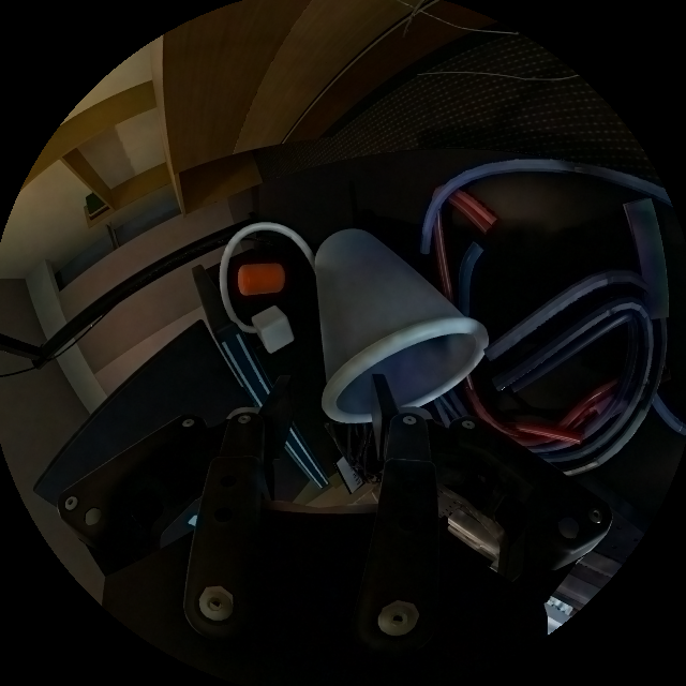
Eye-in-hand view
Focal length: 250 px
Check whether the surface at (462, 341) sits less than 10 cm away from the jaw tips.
yes

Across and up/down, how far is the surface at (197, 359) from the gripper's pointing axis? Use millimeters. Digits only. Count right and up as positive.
-133, -17

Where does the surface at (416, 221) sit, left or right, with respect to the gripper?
right

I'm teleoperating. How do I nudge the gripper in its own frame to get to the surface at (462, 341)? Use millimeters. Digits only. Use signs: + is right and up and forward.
70, 23, 10

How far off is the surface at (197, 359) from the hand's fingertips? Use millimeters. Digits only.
159

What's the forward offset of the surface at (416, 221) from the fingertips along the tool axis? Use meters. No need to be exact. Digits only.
0.04

